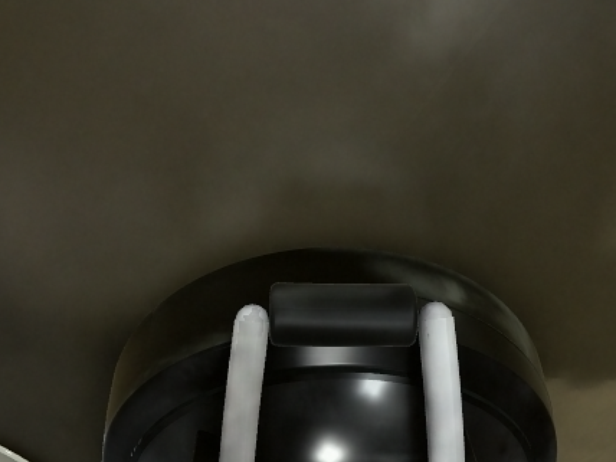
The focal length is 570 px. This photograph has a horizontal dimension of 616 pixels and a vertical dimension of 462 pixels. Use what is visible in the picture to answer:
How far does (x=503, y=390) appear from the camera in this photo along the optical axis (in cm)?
9.0

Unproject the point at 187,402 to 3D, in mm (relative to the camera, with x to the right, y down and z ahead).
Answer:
(-19, 28, 89)

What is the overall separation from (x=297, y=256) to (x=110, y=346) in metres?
0.05

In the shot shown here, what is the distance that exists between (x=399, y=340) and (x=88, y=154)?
60mm

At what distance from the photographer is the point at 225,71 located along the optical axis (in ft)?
0.29

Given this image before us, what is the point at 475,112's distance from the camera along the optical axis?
9.0 centimetres

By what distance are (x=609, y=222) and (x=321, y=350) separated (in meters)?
0.06

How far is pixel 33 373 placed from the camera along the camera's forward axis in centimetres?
11.7

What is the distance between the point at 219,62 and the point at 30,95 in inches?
1.34

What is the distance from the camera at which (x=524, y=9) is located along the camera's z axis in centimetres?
8.2

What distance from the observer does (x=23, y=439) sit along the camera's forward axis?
12.9 centimetres

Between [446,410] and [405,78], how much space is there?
5.1cm

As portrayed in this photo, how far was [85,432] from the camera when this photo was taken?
0.13 meters

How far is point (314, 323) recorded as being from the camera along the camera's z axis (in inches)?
3.10

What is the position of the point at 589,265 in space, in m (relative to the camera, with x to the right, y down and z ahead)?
(0.055, 0.008, 0.104)

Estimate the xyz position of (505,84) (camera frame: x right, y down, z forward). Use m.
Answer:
(0.033, -0.024, 0.088)

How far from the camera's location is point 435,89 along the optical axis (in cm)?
8.8
